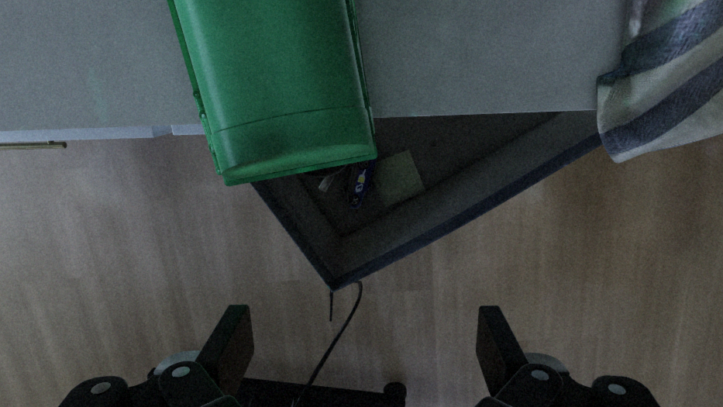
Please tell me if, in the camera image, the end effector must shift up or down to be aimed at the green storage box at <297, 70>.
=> I'd say up.
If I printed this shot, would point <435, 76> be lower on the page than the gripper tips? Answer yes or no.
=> No.
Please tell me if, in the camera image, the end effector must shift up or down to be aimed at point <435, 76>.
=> I'd say up.
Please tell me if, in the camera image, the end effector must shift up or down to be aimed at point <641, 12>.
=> I'd say up.
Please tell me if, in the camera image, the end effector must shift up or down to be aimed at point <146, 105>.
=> I'd say up.
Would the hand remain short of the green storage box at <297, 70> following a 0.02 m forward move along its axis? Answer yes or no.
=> yes
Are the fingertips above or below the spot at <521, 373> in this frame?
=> In the frame, the fingertips are above the spot at <521, 373>.
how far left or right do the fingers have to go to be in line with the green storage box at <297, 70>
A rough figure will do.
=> Best guess: 0.03 m to the left.
